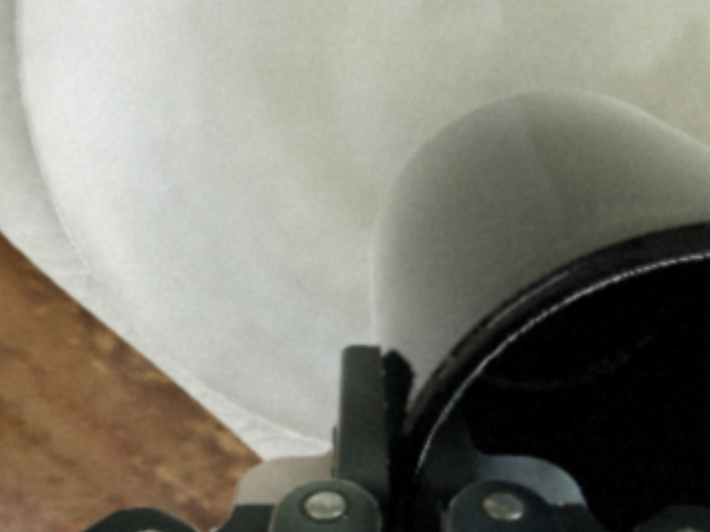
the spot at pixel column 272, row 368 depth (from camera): 239 mm
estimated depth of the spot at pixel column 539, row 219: 106 mm
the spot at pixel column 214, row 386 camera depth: 232 mm
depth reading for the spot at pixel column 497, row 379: 196 mm
